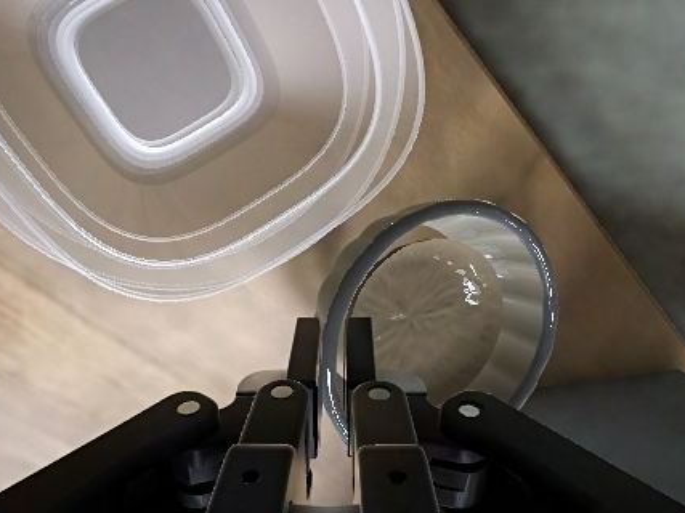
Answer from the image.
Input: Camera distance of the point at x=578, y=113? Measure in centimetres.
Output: Maybe 18.4 cm.
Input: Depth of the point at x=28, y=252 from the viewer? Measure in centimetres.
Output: It's 14.8 cm away.
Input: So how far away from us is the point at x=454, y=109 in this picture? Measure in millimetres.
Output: The depth is 182 mm.
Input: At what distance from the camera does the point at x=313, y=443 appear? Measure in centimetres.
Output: Close to 13.4 cm.
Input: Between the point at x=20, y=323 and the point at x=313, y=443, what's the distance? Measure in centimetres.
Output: Roughly 8.7 cm in a straight line.
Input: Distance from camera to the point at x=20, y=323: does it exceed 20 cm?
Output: nope
